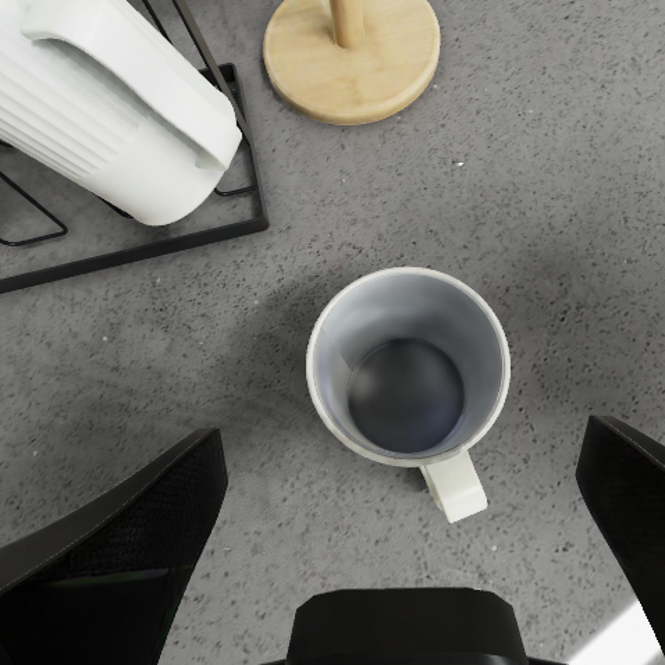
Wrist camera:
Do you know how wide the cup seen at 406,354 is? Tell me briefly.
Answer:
Approximately 0.081 m.
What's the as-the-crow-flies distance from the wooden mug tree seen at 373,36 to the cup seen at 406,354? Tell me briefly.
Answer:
The distance is about 0.235 m.
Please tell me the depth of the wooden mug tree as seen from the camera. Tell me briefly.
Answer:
Estimated at 0.314 m.
